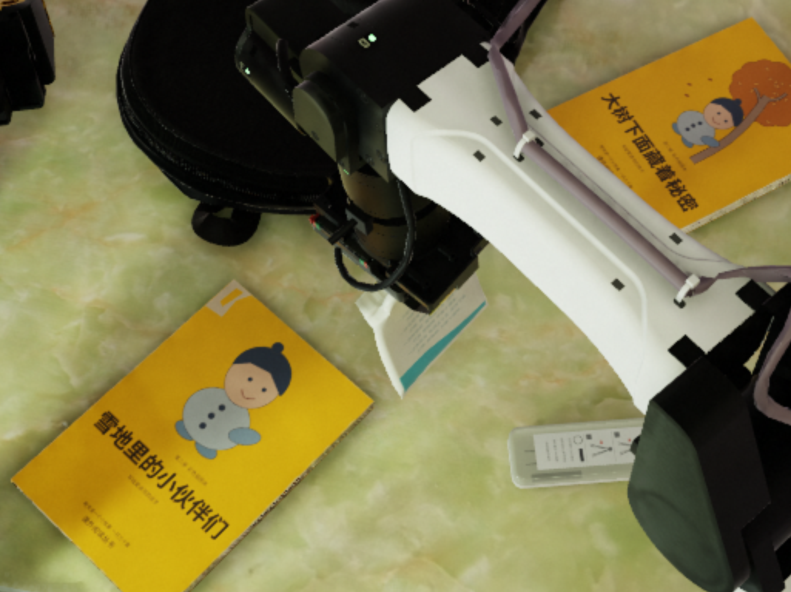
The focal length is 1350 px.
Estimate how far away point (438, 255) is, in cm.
77.7
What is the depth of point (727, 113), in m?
1.086
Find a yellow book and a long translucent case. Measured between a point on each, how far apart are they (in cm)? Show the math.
Yellow book: pixel (242, 393), depth: about 95.6 cm
Long translucent case: pixel (568, 454), depth: about 94.2 cm
Gap in the image plane: about 23.3 cm
Depth gap = 95.6 - 94.2 = 1.4 cm
Total distance = sqrt(gap in the image plane^2 + depth gap^2) = sqrt(23.3^2 + 1.4^2) = 23.3 cm
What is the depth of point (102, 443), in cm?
93.4
